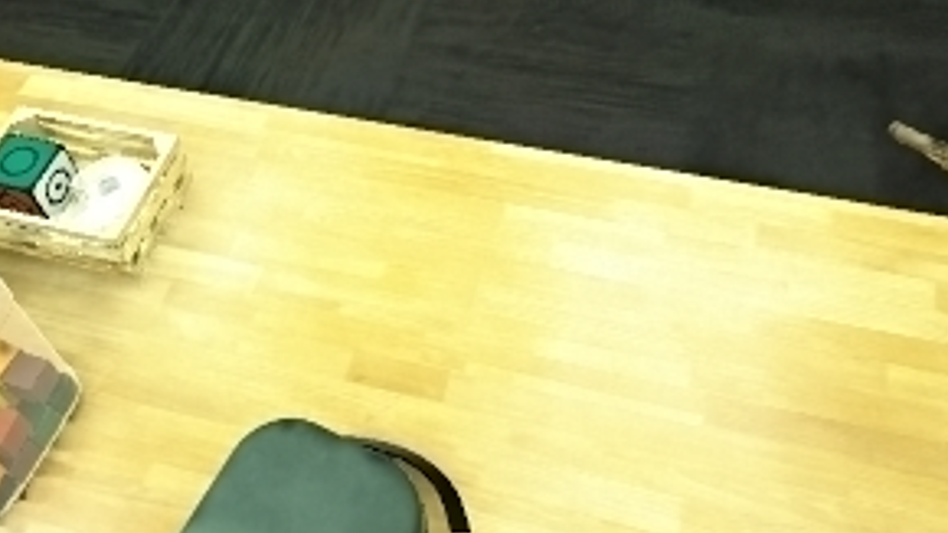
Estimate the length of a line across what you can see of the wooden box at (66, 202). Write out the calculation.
True span ≈ 12.6 cm
Opposite edges: (53, 261), (87, 117)
Span in the image = √((87 - 53)² + (261 - 117)²) = 148 px
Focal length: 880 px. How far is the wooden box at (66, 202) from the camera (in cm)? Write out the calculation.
Depth = focal length × true span / span in the image = 880 × 12.6 / 148 = 74.9 cm
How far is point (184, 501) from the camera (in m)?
0.615
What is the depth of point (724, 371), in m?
0.656
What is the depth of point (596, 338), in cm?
67.9
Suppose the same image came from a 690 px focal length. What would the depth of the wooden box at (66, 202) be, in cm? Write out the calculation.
Depth = focal length × true span / span in the image = 690 × 12.6 / 148 = 58.7 cm
